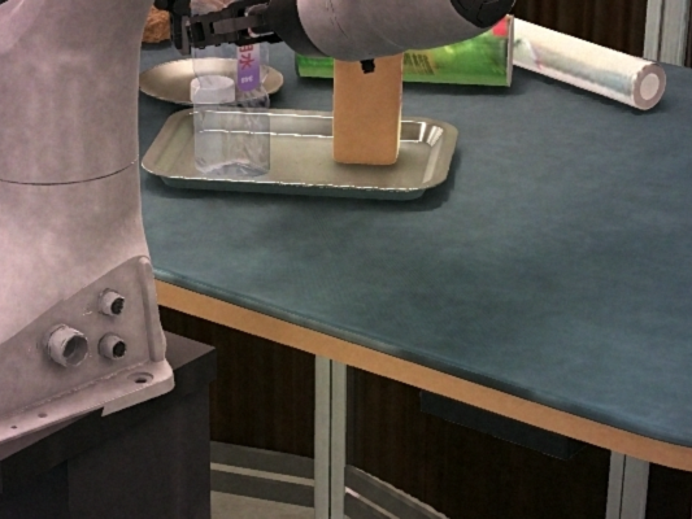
Q: Please tell me the depth of the point at (601, 267) as seen from the camera. Use centimeters. Format: JSON
A: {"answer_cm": 170}
Q: Please tell me the depth of the point at (333, 254) as seen from the camera. Use centimeters. Format: JSON
A: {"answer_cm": 172}
Q: Please tell me the depth of the point at (257, 398) as seen from the camera. Use centimeters. Format: JSON
A: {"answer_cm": 282}
Q: Please tell me the depth of the point at (118, 47) as seen from the camera. Use centimeters. Format: JSON
A: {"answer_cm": 140}
Q: Please tell me the depth of the point at (27, 83) as seen from the camera. Use centimeters. Format: JSON
A: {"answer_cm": 139}
Q: Please tell me the depth of the point at (570, 462) as seen from the camera. Use centimeters. Format: JSON
A: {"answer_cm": 247}
Q: Can you estimate how far the point at (292, 8) is from the point at (118, 47) (centimeters)? Format: JSON
A: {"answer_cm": 30}
Q: Guess how far the point at (292, 8) is from the lens. Use centimeters. Format: JSON
A: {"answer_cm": 168}
